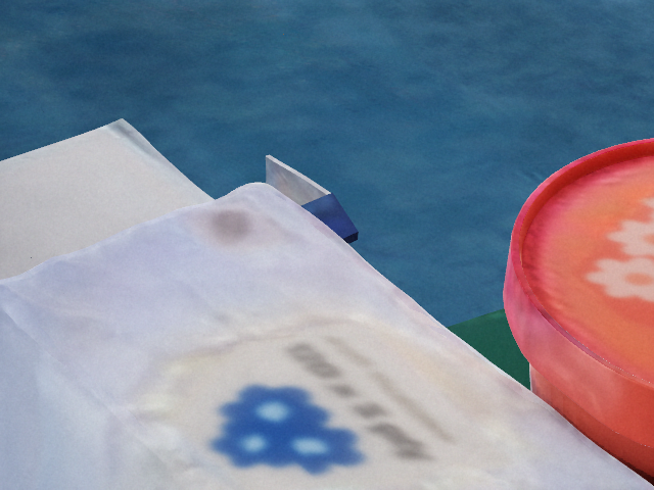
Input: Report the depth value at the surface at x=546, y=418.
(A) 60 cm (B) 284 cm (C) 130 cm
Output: A
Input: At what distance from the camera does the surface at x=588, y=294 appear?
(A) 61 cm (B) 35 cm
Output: A
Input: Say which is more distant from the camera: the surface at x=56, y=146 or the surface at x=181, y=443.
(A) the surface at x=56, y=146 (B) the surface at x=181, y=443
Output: A
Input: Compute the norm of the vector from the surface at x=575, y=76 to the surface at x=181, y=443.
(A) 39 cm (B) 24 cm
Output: A
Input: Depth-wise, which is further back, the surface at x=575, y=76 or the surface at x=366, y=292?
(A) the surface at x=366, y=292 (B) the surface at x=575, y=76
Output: B
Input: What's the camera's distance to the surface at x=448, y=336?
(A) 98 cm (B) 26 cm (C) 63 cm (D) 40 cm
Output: C
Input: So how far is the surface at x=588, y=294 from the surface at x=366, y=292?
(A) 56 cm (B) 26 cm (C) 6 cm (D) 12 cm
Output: C
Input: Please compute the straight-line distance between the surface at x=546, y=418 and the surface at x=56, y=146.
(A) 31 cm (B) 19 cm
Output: A
